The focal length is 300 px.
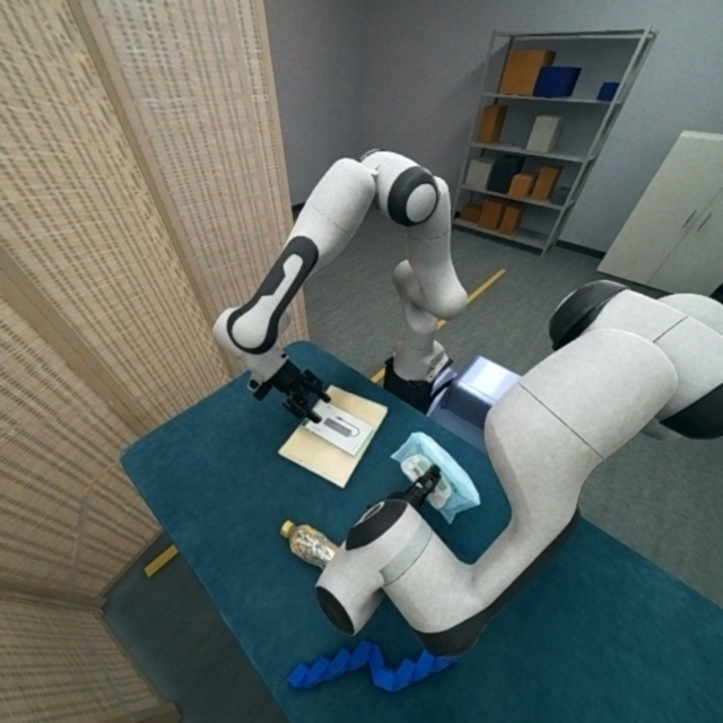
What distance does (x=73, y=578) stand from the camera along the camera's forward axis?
3.400 feet

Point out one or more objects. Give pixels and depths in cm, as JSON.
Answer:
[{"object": "notepad", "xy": [327, 461], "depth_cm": 84.0}, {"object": "blue snake puzzle", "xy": [314, 673], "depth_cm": 53.2}, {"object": "plastic drink bottle", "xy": [312, 550], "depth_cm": 64.2}]

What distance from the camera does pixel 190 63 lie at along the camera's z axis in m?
0.883

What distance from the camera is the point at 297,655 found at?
568 mm

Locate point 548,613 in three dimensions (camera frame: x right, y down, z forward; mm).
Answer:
(388, 524, 620)

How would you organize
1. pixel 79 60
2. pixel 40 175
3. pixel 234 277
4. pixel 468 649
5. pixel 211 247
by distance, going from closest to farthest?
pixel 468 649
pixel 40 175
pixel 79 60
pixel 211 247
pixel 234 277

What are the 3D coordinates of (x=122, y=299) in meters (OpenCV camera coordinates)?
(-0.732, -0.189, 0.914)

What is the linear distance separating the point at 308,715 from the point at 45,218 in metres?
1.159

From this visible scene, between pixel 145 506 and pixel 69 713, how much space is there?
595 millimetres

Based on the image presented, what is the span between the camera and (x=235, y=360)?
1577 mm

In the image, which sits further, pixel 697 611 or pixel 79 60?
pixel 79 60

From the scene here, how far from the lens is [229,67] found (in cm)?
94.9

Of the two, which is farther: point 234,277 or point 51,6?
point 234,277

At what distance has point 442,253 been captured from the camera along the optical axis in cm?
73.5

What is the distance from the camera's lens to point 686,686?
21.69 inches

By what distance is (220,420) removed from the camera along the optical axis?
935mm

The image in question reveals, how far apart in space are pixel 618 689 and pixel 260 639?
67.1 cm

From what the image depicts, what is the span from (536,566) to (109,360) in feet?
3.711
